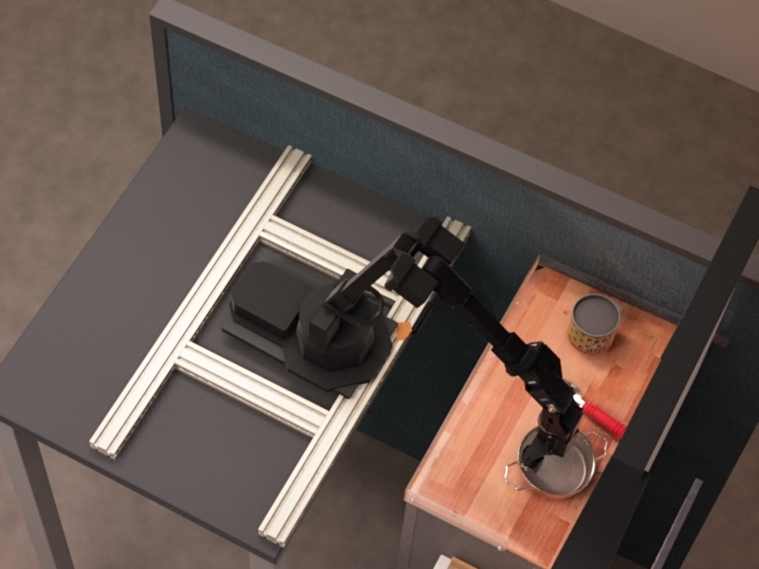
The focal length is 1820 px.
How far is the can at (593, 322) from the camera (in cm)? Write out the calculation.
Physical size ≈ 8.8 cm
Edges: (586, 354), (601, 294)
Size in the image = √((601 - 586)² + (354 - 294)²) = 62 px
Depth = focal length × physical size / size in the image = 1820 × 8.8 / 62 = 258.3 cm
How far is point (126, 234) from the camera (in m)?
2.69
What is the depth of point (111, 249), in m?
2.67
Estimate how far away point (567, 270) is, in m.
2.66
